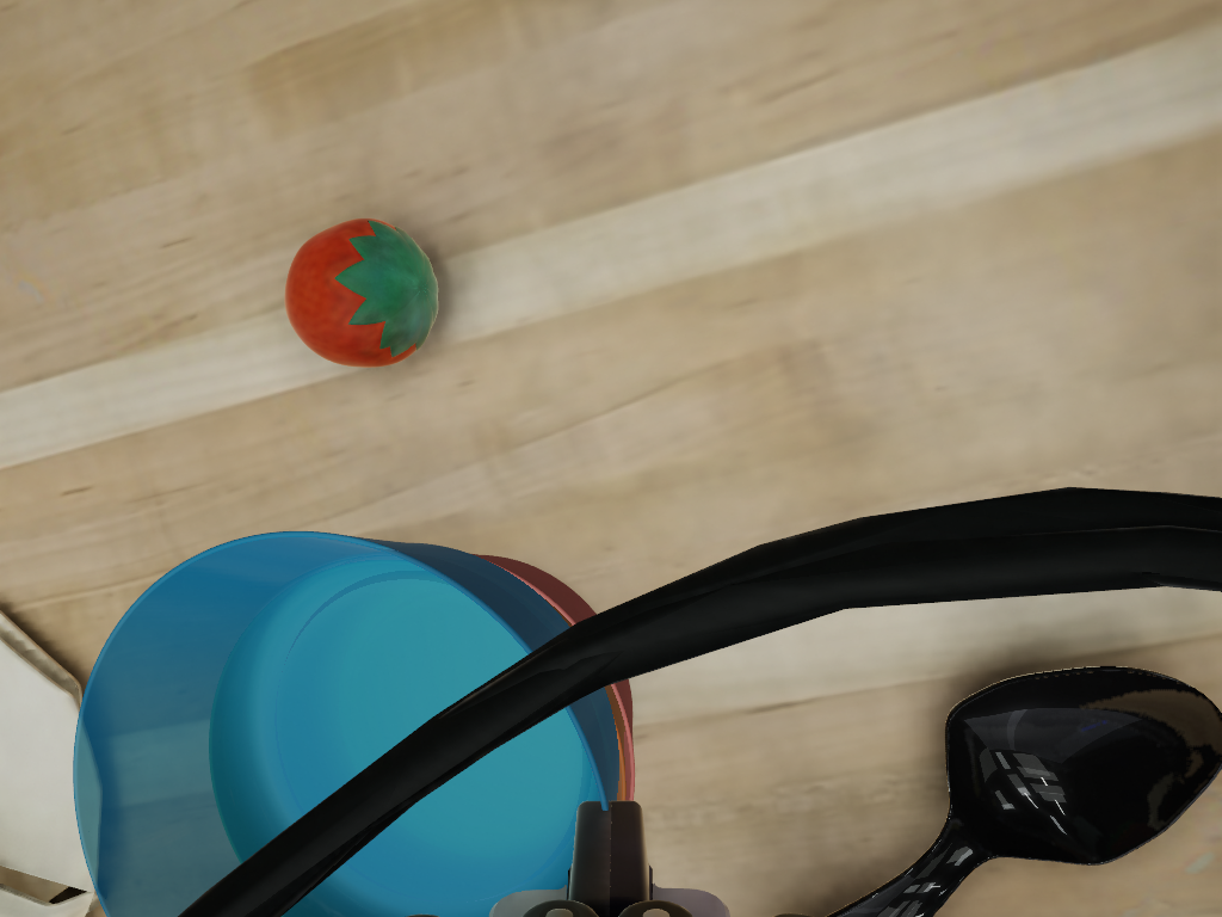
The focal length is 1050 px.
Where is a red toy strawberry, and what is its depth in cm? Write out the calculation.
Location: (364, 281)
Edge pixels: (285, 293), (437, 293)
Apparent span = 437 - 285 = 152 px
True span: about 4.4 cm
Depth = focal length * true span / apparent span = 1050 * 4.4 / 152 = 30.4 cm
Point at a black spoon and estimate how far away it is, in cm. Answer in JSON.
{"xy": [1072, 732], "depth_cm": 29.1}
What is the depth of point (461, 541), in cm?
34.1
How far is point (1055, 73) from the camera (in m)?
0.282
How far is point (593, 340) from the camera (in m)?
0.322
